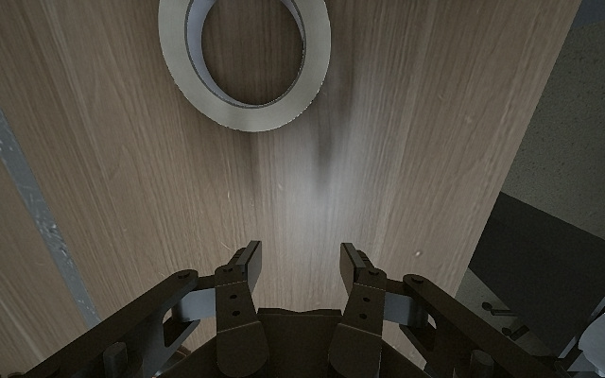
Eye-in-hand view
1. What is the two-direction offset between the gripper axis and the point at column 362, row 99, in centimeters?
right: 5.2, then up: 11.5
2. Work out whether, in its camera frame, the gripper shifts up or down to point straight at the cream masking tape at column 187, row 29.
up
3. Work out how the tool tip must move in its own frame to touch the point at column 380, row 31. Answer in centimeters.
right: 6.1, then up: 16.2, then forward: 4.4
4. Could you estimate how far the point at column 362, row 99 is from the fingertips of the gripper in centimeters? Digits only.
13.9
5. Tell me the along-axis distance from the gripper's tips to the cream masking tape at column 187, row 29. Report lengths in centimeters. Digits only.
2.0
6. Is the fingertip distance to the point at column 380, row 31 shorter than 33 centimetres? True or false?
true
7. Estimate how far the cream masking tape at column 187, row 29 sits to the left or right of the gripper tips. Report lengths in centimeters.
left: 7.6
